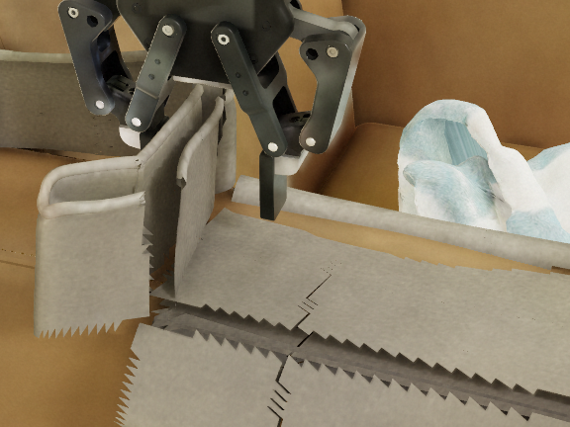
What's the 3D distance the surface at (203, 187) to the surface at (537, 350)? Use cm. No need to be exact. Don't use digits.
Eighteen centimetres
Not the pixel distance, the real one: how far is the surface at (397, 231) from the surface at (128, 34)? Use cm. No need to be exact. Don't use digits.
Twenty-five centimetres
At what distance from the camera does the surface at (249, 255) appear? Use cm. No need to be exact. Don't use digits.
Fifty-seven centimetres
